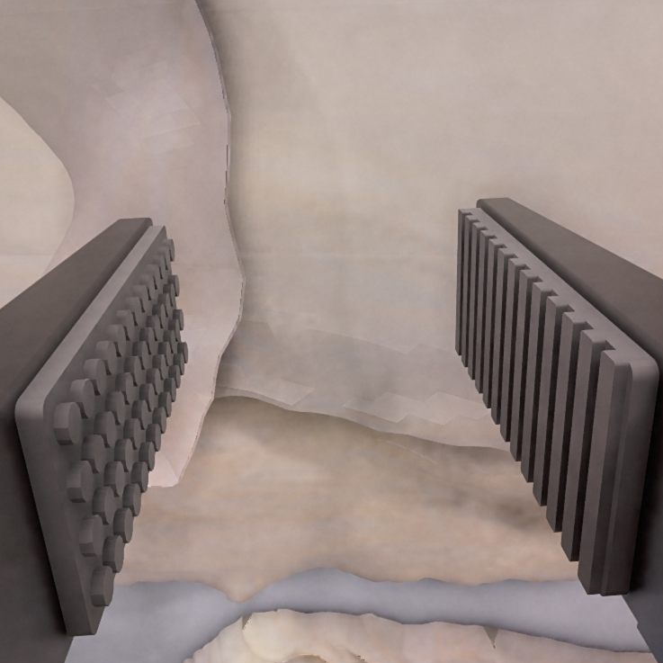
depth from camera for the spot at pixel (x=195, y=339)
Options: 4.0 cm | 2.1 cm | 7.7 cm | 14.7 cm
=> 14.7 cm
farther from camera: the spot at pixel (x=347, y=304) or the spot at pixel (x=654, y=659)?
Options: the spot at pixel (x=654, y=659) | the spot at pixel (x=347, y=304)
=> the spot at pixel (x=654, y=659)
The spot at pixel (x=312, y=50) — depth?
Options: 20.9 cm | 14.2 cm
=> 14.2 cm
